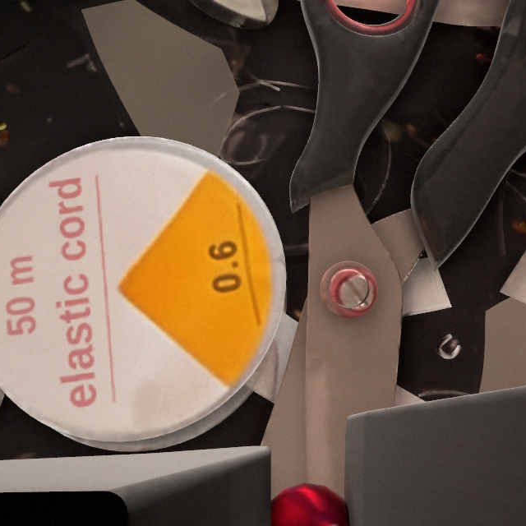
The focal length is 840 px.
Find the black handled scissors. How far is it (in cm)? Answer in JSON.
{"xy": [358, 342], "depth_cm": 16.8}
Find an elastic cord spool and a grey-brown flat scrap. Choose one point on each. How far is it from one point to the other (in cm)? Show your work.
Elastic cord spool: pixel (136, 234), depth ≈ 17.4 cm
Grey-brown flat scrap: pixel (154, 108), depth ≈ 19.7 cm
Gap in the image plane ≈ 3.0 cm
Depth gap = 19.7 − 17.4 = 2.3 cm
Straight-line distance = √(gap in the image plane² + depth gap²) = √(3.0² + 2.3²) = 3.8 cm
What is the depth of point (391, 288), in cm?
17.1
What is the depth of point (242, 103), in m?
0.198
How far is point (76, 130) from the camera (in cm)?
19.9
